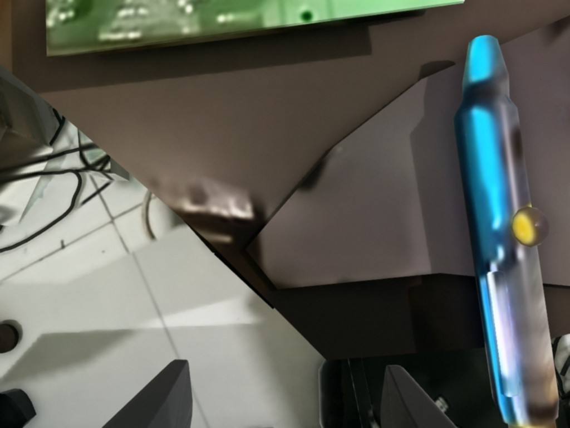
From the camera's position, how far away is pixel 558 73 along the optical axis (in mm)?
199

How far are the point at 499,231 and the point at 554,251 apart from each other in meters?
0.03

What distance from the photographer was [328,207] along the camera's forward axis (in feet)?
0.64

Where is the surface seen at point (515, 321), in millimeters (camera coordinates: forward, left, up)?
(171, -75, -35)

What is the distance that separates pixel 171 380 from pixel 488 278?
117 millimetres

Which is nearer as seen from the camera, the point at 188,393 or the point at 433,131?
the point at 188,393

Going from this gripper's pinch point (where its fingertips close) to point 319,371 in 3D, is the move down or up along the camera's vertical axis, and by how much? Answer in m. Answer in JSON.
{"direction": "down", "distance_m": 0.195}

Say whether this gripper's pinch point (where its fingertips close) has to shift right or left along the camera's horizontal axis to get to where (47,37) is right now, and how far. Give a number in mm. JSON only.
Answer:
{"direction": "left", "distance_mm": 83}

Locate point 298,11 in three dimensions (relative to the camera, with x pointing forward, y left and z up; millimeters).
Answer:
(178, -4, 69)

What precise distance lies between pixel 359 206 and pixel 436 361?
2.011 ft

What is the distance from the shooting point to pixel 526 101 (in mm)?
198

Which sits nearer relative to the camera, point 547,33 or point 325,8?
point 325,8

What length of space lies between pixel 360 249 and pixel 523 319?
59mm

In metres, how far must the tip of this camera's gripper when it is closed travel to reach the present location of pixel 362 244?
0.09

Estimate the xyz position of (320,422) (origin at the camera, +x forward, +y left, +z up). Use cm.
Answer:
(75.6, -5.2, -30.0)

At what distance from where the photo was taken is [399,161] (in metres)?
0.20

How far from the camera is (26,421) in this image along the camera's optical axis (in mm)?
764

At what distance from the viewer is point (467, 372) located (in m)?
0.74

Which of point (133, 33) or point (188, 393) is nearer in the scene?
point (188, 393)

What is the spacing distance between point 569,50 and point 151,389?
0.638 feet

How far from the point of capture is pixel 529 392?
16.9cm

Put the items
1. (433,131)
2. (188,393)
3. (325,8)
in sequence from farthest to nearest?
(433,131) > (325,8) > (188,393)

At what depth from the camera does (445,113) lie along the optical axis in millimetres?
199

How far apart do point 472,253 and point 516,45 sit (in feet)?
0.27

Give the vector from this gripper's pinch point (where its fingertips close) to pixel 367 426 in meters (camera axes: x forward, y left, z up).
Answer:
(0.611, -0.113, -0.256)

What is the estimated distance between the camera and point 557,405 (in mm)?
172

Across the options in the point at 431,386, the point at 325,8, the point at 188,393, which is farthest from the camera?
the point at 431,386
